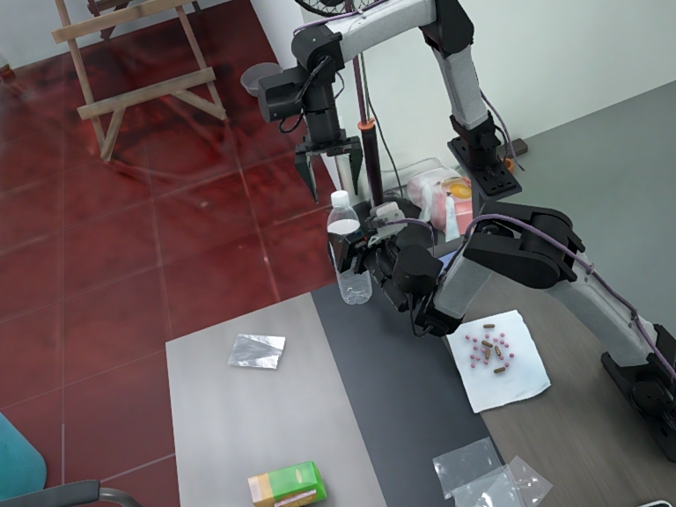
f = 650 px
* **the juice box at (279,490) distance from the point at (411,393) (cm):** 28.3
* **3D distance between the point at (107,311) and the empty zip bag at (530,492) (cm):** 184.1
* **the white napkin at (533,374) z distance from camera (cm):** 111.5
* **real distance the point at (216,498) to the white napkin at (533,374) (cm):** 57.2
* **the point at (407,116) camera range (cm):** 231.8
